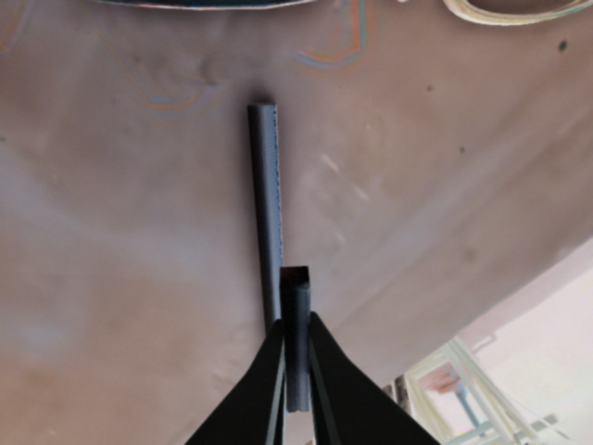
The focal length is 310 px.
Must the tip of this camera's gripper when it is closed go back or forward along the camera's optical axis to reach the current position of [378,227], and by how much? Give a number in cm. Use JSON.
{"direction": "forward", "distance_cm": 4.9}

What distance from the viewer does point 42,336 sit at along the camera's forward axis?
18.4cm

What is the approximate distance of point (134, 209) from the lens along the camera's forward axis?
0.152 m

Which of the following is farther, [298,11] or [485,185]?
[485,185]

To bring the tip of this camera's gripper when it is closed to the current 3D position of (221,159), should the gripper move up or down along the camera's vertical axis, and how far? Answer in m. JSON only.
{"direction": "up", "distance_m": 0.067}

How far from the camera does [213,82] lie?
0.128 m

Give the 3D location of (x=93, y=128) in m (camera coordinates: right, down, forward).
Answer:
(-0.089, -0.041, 0.135)

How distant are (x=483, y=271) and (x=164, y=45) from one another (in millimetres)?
194

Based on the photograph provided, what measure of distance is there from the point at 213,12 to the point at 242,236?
9.8 centimetres

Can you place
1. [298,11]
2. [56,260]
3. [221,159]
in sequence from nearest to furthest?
[298,11] < [221,159] < [56,260]

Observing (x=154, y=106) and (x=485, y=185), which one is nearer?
(x=154, y=106)

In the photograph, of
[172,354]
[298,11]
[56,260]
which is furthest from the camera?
[172,354]

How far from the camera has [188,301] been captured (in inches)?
6.99

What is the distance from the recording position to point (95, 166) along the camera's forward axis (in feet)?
0.466

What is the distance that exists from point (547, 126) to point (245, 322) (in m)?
0.184

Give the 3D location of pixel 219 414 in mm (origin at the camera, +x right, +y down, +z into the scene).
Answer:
(-15, 38, 61)

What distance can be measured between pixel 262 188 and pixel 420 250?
0.093 m

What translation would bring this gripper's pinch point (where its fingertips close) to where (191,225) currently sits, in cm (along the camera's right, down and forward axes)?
(-5.3, -3.7, 4.4)

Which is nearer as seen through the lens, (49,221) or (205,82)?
(205,82)

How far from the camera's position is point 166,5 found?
0.105 meters

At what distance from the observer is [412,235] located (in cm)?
16.4

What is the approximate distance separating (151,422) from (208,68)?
0.235 m

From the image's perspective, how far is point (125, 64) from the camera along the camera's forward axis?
0.124m

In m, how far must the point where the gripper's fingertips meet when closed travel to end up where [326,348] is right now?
0.033

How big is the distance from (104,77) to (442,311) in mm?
211

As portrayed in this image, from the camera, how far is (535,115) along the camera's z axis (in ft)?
0.456

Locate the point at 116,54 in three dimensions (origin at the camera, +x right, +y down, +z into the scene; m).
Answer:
(-0.072, -0.067, 0.123)
